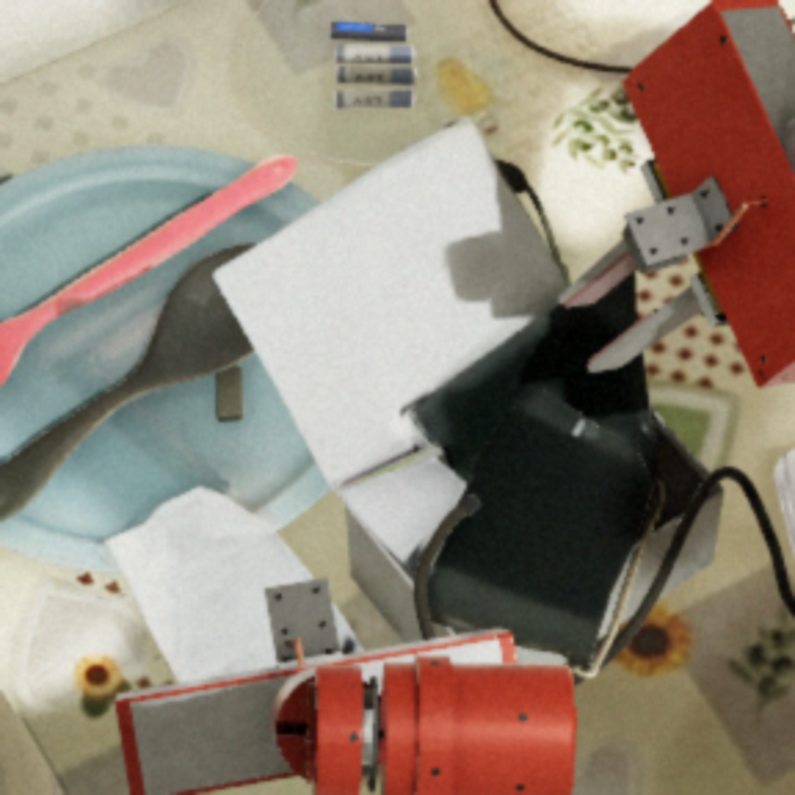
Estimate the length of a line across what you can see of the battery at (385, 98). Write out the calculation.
Physical size ≈ 4.5 cm
Edges: (334, 101), (416, 97)
Size in pixels = √((416 − 334)² + (101 − 97)²) = 82 px
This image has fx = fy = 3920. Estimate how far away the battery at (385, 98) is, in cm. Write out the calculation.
Distance from the camera = focal length × physical size / size in pixels = 3920 × 4.5 / 82 = 215.1 cm
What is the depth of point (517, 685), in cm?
144.7
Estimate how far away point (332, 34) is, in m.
2.165
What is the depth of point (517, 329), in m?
1.971
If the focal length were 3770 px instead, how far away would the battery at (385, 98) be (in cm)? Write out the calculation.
Distance from the camera = focal length × physical size / size in pixels = 3770 × 4.5 / 82 = 206.9 cm
